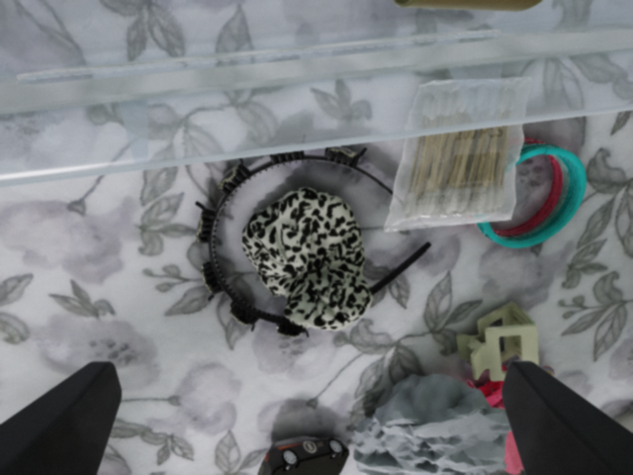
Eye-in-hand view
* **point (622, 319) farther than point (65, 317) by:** 3.1 in.
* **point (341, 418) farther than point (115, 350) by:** 2.2 in.
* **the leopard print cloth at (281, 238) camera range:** 9.2 in.
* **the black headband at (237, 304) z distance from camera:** 10.2 in.
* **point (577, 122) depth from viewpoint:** 10.4 in.
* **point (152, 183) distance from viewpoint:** 9.3 in.
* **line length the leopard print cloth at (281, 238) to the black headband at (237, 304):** 2.2 in.
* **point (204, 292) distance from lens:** 10.6 in.
